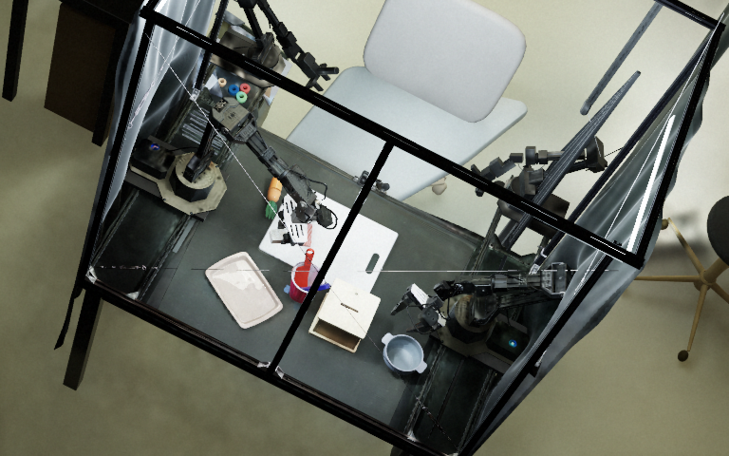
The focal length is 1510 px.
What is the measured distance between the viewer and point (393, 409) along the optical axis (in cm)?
442.4

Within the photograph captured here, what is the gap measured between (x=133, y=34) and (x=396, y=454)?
216.2cm

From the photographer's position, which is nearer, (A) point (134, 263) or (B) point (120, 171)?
(B) point (120, 171)

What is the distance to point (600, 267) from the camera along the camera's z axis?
340.6 cm

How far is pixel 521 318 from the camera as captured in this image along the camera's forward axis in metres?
4.709

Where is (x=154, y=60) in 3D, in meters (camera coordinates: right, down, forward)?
(-0.526, -0.419, 3.788)

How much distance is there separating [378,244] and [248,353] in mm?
572

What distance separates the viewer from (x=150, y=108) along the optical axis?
444.0 cm

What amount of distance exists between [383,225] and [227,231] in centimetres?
50.1

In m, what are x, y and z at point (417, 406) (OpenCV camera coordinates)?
(0.154, 0.521, 4.431)

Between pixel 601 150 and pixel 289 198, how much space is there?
988 millimetres

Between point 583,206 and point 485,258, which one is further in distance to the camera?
point 485,258

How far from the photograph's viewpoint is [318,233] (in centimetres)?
464.1

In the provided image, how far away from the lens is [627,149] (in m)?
4.186

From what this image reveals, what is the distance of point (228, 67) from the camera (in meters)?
4.826

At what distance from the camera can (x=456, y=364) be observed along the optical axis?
4.556 m

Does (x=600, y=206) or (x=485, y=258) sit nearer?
(x=600, y=206)
